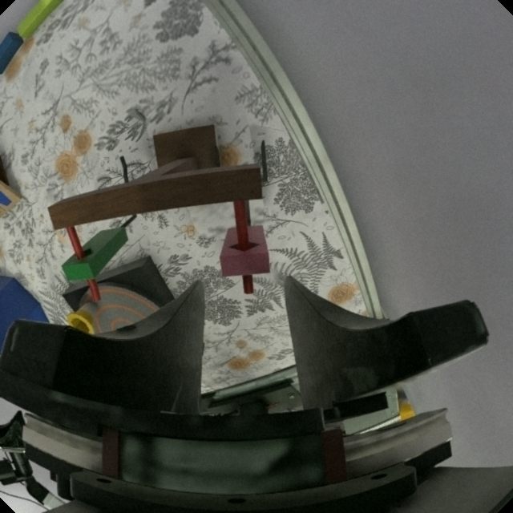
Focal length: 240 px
How far away is the brown stand @ <187, 167> from the hand's fingertips, in cm?

About 11.1 cm.

Estimate the left/right move needed to align the gripper with the spot at pixel <245, 179>. Use cm.

0.4 cm right.

Looking at the image, does the spot at pixel <209, 188> sit to the right of the end effector? (Y/N)

N.

How far ahead, along the approach direction, is the spot at pixel <245, 179> from the gripper fingers, in cm?

About 1.9 cm.

Compute the distance from the fingertips to the spot at pixel <224, 172>. Use cm.

About 6.0 cm.

